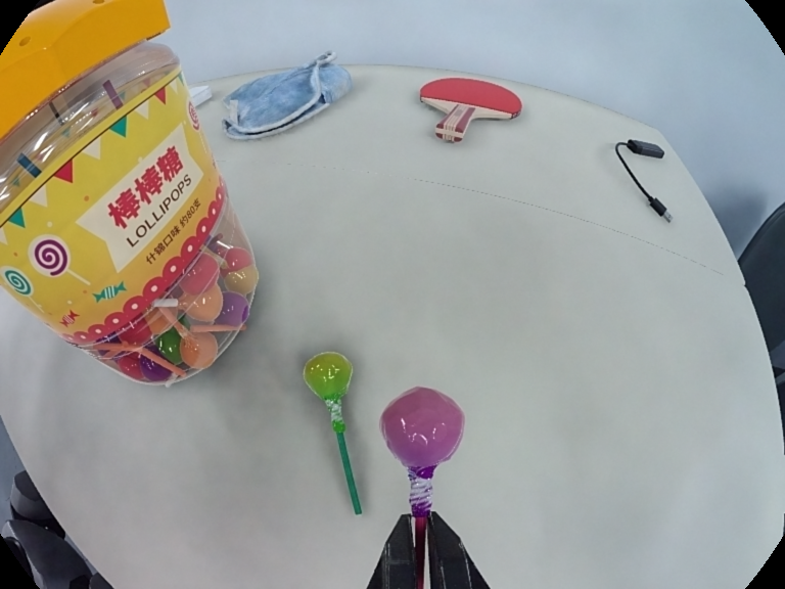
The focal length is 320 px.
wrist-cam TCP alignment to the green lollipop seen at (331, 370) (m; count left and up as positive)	[0.040, 0.023]
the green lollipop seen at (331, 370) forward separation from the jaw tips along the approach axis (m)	0.069
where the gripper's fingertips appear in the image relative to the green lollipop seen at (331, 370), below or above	below
